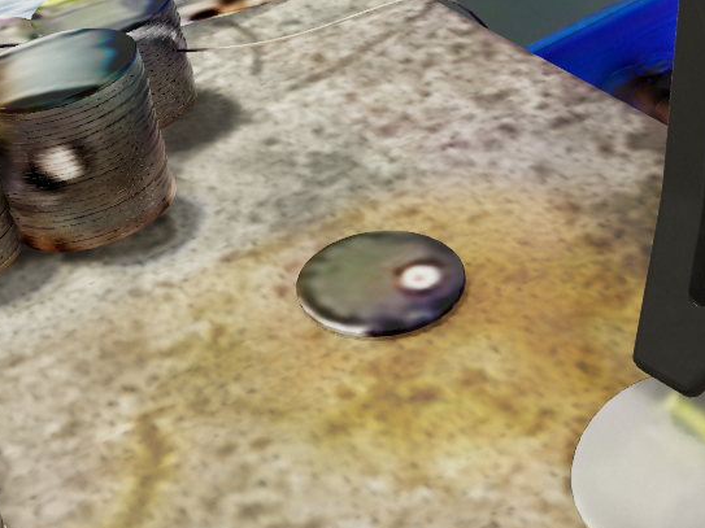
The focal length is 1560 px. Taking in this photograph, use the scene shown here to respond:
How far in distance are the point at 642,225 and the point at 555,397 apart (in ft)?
0.205

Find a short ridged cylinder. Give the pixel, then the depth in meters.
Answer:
(53, 72), 0.377 meters

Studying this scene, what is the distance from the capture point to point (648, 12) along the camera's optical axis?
55.94 inches

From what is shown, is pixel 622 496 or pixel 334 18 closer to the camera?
pixel 622 496

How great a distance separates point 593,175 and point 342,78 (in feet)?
0.301

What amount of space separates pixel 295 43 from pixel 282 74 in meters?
0.018

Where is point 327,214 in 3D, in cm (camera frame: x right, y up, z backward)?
(-0.6, 1.2, -38.5)

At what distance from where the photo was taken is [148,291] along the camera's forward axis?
37.1 centimetres

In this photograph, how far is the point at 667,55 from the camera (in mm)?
1440

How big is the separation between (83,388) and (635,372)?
12.0 centimetres

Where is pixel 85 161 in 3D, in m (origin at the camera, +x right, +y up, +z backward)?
(-0.064, 0.024, -0.375)

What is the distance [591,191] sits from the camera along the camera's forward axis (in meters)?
0.375

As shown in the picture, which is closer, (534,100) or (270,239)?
(270,239)

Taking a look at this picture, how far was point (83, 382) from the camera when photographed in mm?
347

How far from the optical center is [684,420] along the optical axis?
28.9 cm

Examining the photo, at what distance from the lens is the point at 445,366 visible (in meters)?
0.331

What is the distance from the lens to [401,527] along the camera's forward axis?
0.294m
